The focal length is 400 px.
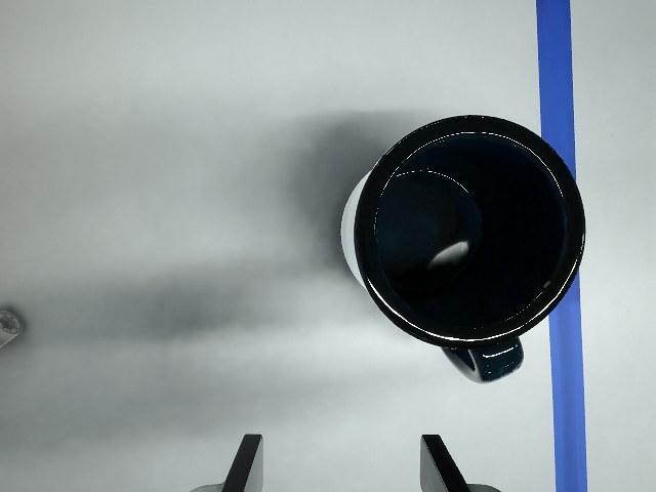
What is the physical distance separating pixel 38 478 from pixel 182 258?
169 millimetres

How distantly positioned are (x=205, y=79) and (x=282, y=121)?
0.05m

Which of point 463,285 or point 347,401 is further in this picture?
point 347,401

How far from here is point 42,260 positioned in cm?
24.9

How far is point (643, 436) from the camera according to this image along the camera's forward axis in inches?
11.38

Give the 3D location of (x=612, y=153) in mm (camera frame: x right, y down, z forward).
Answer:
(196, -64, 275)

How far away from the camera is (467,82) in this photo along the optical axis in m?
0.26

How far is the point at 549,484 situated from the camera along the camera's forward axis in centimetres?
28.5

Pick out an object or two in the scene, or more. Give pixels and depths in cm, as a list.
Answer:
- dark teal mug (462, 259): 25.4 cm

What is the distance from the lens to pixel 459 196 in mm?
250

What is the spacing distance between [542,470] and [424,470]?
0.638ft

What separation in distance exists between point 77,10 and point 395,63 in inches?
7.79

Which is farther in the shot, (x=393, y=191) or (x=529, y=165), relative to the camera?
(x=393, y=191)

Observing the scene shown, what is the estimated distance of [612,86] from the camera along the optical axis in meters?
0.27

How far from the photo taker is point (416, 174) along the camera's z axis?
250 millimetres

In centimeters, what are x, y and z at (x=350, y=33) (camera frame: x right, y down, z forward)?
(1.4, -13.6, 25.6)

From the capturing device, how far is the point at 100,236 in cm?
25.1
